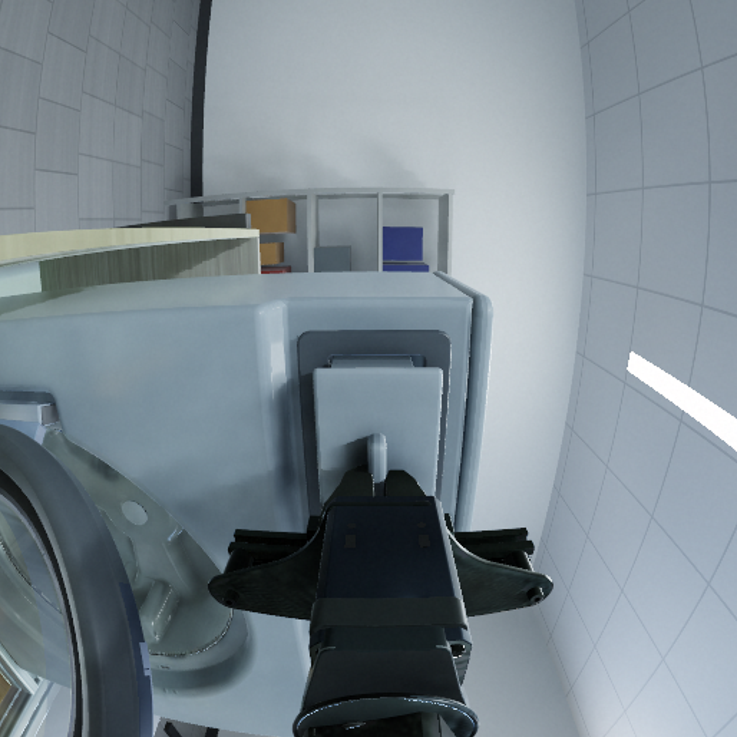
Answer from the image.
The camera is separated from point (121, 333) by 173 mm.
Point (465, 559) lies at roughly 106 mm from the camera.
The actual distance between point (417, 436) and point (161, 393) is close to 115 mm.
From the viewpoint of this photo, point (13, 399) is 203 mm away.
From the camera, point (460, 524) is more distant than point (161, 393) by 39 mm.
From point (460, 524) to point (214, 697) it is 252 mm.
